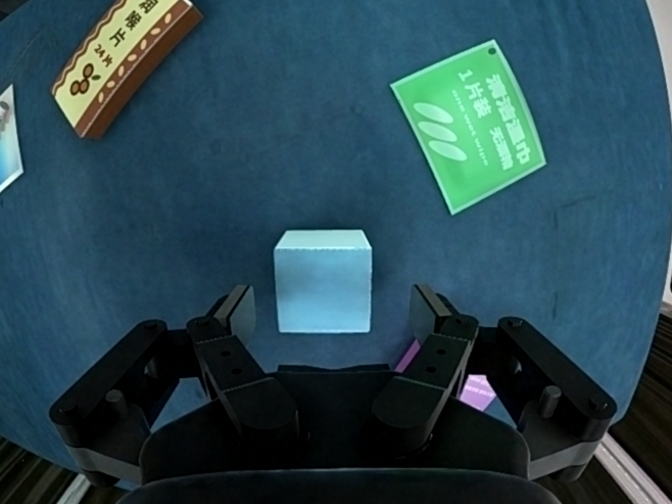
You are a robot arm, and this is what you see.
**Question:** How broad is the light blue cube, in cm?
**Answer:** 4.9

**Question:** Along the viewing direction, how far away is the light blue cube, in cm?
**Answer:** 16.4

